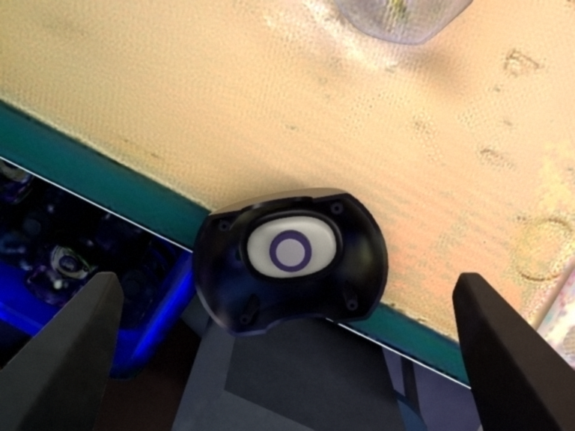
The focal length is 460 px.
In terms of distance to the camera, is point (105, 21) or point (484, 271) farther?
point (484, 271)

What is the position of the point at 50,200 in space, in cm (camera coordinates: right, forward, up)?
(-25.3, 48.9, 1.6)

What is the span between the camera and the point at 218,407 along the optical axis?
27.9 cm

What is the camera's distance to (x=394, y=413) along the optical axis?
34.3 centimetres

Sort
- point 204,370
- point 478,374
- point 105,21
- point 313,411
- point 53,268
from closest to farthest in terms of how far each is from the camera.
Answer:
point 478,374 → point 105,21 → point 313,411 → point 204,370 → point 53,268

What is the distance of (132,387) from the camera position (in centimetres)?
83.2

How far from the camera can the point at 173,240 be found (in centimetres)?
24.6

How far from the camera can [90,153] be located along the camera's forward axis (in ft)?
0.758

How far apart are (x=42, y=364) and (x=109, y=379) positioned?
80.1 cm

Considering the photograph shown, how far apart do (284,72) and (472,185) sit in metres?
0.108

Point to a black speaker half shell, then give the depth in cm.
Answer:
(299,236), 21.8 cm

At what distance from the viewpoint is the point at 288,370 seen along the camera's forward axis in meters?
0.324

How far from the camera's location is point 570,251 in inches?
9.44

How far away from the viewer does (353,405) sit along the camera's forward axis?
0.326 meters

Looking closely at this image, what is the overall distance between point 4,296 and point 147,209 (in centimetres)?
34.0

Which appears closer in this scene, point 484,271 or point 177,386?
point 484,271

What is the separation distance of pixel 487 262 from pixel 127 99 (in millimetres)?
200

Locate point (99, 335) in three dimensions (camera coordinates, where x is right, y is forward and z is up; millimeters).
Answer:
(-43, 105, -27)
